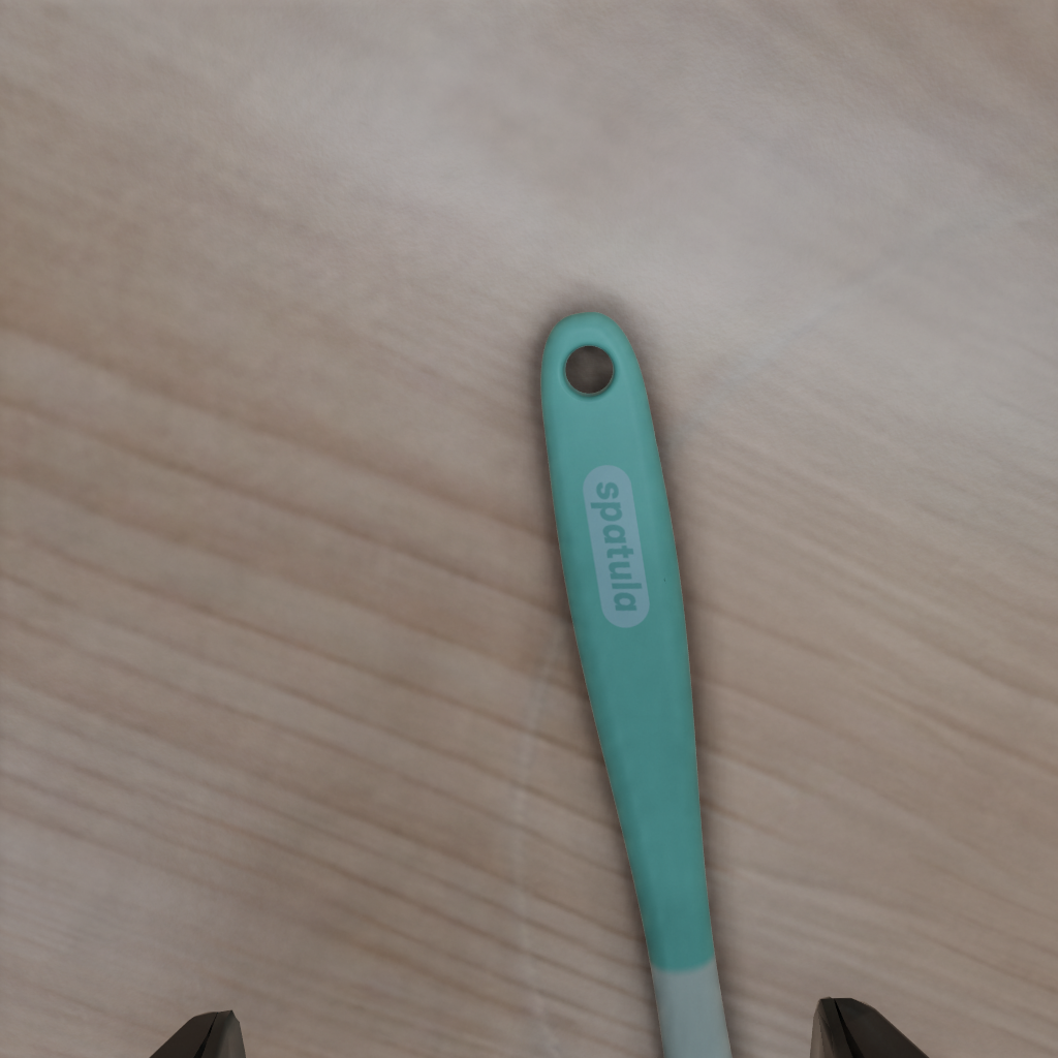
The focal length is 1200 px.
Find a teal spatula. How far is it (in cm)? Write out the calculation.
Pixel: (631, 574)
Endpoints: (589, 695), (691, 679)
Size in the image = √((691 − 589)² + (695 − 679)²) = 103 px
Real size ≈ 1.6 cm
Depth = focal length × real size / size in the image = 1200 × 1.6 / 103 = 18.6 cm
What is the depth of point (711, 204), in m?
0.18
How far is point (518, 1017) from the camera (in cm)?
20.1
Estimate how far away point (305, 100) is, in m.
0.17
